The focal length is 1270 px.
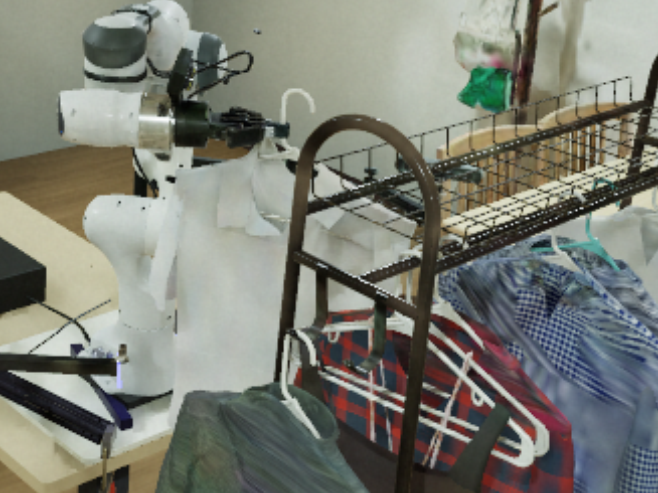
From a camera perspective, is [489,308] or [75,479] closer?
[489,308]

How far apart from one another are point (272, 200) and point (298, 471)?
56.8cm

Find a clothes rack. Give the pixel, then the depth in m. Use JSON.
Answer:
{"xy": [421, 316], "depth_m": 1.461}

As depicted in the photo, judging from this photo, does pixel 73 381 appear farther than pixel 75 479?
Yes

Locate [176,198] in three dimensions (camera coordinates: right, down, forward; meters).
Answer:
(-0.254, -0.080, 2.103)

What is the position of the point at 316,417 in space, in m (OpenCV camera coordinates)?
(-0.015, 0.219, 1.620)

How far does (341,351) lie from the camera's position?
183.6cm

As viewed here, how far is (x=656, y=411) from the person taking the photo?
182.8 centimetres

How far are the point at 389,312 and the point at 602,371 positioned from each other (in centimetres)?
36.0

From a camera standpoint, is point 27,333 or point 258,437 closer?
point 258,437

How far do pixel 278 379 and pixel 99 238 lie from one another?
822 millimetres

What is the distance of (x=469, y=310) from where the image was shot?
2027mm

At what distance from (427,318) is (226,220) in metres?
0.67

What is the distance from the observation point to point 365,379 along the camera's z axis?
1.82m

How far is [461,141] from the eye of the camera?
12.473ft

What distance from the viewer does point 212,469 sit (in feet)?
5.75

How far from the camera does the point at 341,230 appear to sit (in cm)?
199.8

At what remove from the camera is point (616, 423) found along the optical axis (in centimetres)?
189.3
